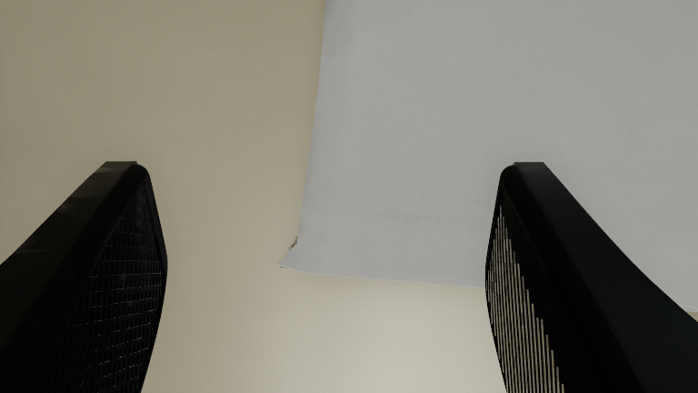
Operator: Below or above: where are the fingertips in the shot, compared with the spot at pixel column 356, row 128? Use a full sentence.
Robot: The fingertips appear below the spot at pixel column 356, row 128 in the shot.
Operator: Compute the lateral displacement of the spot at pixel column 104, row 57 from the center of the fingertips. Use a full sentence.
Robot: In the left-right direction, the spot at pixel column 104, row 57 is displaced from the claw by 0.043 m left.
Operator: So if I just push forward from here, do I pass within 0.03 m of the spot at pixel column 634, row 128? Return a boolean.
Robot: false
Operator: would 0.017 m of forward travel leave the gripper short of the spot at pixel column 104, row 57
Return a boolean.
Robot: true
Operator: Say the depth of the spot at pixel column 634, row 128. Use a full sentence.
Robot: Looking through the camera, the spot at pixel column 634, row 128 is about 0.141 m away.
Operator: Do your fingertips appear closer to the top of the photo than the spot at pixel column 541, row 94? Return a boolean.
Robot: False.
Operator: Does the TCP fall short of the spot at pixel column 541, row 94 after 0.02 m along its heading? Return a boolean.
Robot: true
